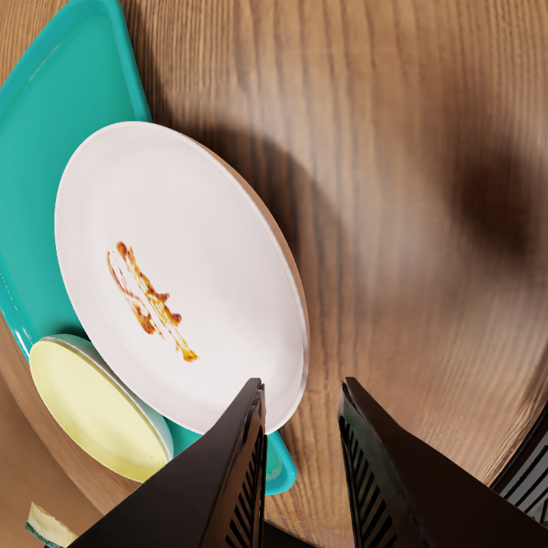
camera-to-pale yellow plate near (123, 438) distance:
27 centimetres
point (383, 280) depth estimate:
15 centimetres
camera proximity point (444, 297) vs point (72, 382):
point (444, 297)
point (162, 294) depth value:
17 centimetres
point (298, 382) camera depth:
13 centimetres
